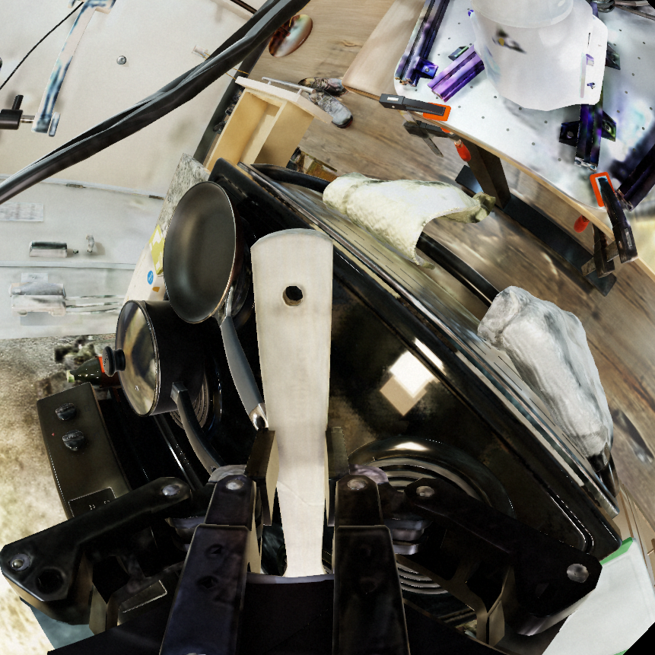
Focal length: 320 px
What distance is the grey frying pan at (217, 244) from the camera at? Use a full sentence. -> The z-distance from the camera to the grey frying pan at (217, 244) is 45.1 cm.
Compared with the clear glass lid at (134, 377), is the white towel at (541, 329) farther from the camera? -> No.
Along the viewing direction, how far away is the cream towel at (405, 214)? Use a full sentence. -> The camera is separated from the cream towel at (405, 214) by 35.3 cm.
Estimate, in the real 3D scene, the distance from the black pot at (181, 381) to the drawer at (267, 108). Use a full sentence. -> The actual distance between the black pot at (181, 381) and the drawer at (267, 108) is close to 65.1 cm.
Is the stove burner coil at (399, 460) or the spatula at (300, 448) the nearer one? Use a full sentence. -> From the camera's viewpoint, the closer of the stove burner coil at (399, 460) and the spatula at (300, 448) is the spatula.
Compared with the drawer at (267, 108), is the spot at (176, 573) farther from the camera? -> No.
